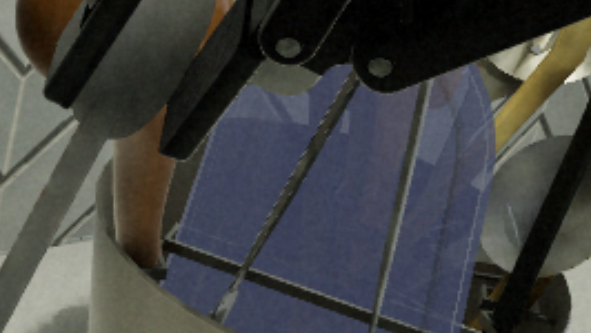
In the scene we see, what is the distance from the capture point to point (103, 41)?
0.948ft

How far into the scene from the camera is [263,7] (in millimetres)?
290

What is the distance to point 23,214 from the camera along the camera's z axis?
30.64 inches

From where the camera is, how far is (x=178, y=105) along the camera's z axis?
1.031 ft

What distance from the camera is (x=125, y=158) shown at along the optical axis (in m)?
0.499

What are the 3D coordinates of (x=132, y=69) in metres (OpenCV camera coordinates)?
(-0.036, -0.021, 0.320)

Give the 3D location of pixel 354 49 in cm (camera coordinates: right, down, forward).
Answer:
(1.2, -2.3, 28.6)

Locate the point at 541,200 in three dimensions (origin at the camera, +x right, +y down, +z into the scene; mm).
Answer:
(103, 14, 606)

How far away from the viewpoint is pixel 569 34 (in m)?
0.570

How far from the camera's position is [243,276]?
1.893 ft

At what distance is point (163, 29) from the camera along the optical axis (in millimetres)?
320

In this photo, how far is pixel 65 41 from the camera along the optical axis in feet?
0.998
